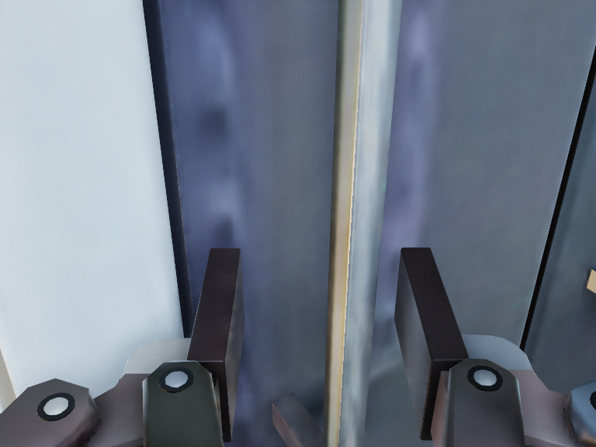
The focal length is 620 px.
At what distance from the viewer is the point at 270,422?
218 mm

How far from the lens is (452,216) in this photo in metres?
0.215

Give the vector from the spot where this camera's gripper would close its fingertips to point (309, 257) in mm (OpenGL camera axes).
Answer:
(-2, 4, -41)

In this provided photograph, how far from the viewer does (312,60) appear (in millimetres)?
158

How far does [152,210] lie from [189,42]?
0.139 feet

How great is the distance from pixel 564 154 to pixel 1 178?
0.197m

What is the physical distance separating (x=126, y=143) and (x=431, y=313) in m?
0.067

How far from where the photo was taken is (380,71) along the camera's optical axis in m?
0.115

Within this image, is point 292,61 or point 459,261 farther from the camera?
point 459,261

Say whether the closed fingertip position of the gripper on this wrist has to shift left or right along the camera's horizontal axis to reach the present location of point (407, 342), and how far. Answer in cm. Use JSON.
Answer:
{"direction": "right", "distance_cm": 1.8}

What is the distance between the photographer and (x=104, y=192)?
11.7 cm

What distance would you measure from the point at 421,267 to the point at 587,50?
0.124 metres

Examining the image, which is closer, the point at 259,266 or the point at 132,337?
the point at 132,337

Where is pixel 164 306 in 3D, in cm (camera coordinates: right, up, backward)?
(-3.0, -1.8, -13.6)

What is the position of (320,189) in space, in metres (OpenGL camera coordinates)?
(0.006, 0.010, -0.180)

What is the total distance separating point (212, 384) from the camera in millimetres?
103

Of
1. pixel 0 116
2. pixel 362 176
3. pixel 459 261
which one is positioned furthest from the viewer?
pixel 459 261

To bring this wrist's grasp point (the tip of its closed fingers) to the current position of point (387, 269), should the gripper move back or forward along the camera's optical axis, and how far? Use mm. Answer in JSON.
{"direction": "forward", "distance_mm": 62}

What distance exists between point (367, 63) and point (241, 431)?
14.6 centimetres

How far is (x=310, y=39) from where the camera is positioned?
15.5cm

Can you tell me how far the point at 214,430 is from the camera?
0.094m

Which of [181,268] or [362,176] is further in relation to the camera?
[181,268]

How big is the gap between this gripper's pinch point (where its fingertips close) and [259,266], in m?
0.037

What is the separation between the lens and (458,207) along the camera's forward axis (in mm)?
215

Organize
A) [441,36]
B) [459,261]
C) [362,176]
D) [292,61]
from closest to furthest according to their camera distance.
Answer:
[362,176], [292,61], [441,36], [459,261]

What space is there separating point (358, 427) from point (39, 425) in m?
0.095

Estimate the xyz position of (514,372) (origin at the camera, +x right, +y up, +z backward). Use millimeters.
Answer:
(39, -27, -111)
